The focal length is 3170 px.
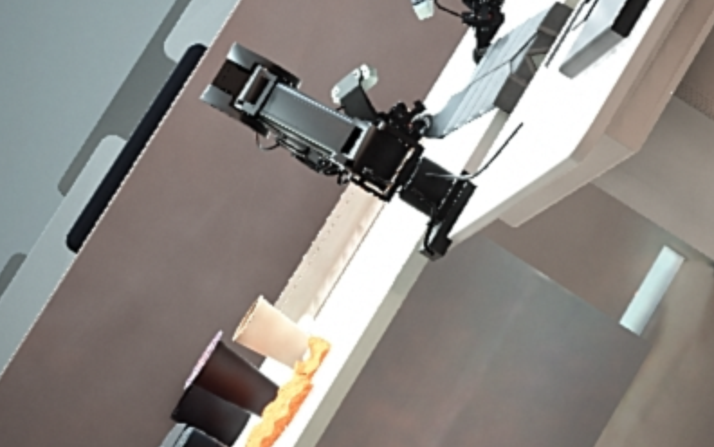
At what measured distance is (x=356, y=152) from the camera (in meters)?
3.761

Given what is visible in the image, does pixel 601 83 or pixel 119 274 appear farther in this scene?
pixel 119 274

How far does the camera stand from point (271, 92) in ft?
12.937

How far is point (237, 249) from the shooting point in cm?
463.4

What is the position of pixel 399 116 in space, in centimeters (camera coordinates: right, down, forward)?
(5.8, -14.7, 434.0)

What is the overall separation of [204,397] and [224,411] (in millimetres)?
35

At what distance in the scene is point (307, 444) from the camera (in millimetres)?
3947

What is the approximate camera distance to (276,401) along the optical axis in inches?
166.62

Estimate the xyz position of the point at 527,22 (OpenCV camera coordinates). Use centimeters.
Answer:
(22.7, -26.8, 421.5)

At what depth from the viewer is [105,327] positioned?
4585 millimetres

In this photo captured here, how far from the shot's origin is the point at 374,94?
469.9 centimetres

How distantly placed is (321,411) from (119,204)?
30.15 inches

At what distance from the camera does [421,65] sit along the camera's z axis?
4718 mm

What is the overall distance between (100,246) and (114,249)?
0.070ft

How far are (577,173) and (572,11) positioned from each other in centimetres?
79.2

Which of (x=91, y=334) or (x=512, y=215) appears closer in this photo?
(x=512, y=215)

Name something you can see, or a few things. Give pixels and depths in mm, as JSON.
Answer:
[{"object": "beige paper cup", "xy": [278, 346], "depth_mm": 4380}, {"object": "orange cloth", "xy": [269, 428], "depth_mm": 4137}, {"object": "dark cup", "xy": [246, 393], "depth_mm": 4381}]

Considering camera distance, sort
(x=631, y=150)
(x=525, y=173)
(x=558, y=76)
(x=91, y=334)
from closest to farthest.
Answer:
(x=631, y=150) → (x=525, y=173) → (x=558, y=76) → (x=91, y=334)
